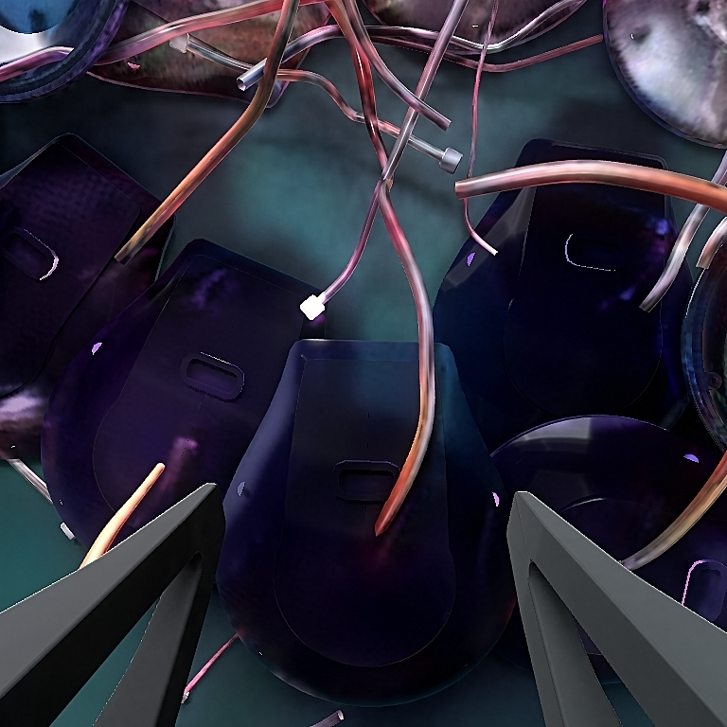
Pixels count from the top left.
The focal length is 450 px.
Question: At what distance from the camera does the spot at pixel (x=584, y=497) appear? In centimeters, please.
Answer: 14.0 cm

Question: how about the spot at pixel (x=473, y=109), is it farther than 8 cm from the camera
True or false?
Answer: true

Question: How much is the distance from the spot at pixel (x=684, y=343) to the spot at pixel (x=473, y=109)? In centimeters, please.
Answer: 10.1 cm

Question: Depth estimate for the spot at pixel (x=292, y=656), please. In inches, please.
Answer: 5.4 in

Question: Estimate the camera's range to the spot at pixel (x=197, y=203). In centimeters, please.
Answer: 16.6 cm

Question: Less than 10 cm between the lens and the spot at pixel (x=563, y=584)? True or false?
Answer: true

